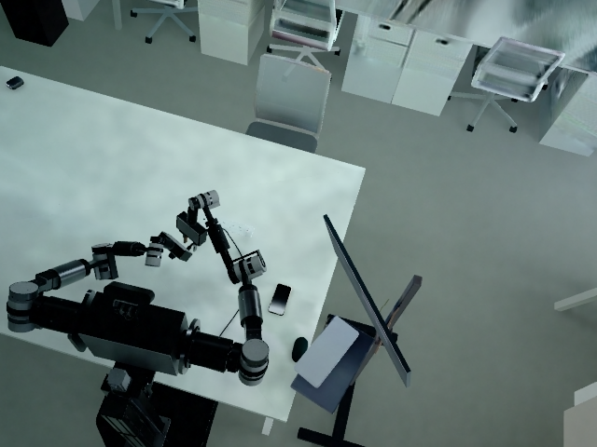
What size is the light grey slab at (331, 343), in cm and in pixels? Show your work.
Real size ≈ 29.9 cm
Edge pixels: (304, 378), (347, 324)
Size in the image = √((347 - 304)² + (378 - 324)²) = 69 px
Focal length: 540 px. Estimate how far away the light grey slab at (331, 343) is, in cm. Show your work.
Distance = focal length · real size / size in the image = 540 · 29.9 / 69 = 234.0 cm
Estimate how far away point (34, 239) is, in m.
2.53
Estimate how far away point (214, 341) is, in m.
1.93
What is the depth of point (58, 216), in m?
2.61
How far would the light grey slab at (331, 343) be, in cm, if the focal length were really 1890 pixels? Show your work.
Distance = focal length · real size / size in the image = 1890 · 29.9 / 69 = 819.0 cm
